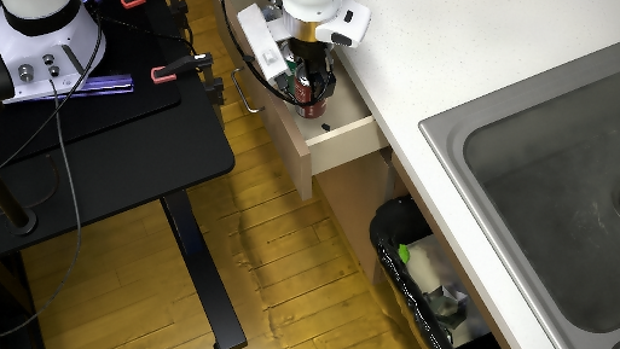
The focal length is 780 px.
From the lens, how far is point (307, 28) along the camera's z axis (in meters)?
1.134

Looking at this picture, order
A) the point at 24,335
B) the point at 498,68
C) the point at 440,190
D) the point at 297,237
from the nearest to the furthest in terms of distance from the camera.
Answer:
1. the point at 440,190
2. the point at 498,68
3. the point at 24,335
4. the point at 297,237

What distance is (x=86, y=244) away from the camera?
210.5cm

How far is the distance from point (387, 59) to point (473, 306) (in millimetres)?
533

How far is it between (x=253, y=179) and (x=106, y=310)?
0.533 meters

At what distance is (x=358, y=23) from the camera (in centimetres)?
114.7

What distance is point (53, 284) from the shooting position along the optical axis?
2.048 m

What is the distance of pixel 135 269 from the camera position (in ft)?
6.776

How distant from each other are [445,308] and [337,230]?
2.054 feet

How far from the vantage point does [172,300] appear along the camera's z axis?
2.021 metres

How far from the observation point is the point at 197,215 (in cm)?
214.4

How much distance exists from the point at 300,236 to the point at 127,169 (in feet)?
3.025

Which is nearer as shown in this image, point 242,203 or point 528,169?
point 528,169

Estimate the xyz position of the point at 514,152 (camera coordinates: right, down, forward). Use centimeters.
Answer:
(34.6, -3.7, 133.9)

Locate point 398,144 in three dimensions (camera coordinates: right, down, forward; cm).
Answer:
(13.8, -4.7, 123.2)

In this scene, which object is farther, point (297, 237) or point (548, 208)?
point (297, 237)

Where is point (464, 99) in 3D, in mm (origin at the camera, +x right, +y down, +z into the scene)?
(249, -120, 1268)

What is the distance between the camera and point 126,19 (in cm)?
138.2

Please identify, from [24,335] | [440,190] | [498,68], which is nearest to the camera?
[440,190]

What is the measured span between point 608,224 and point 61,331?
135.6cm

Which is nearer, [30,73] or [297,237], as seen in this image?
[30,73]

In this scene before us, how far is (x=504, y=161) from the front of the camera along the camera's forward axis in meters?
1.338

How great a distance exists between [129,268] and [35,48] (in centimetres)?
96.8
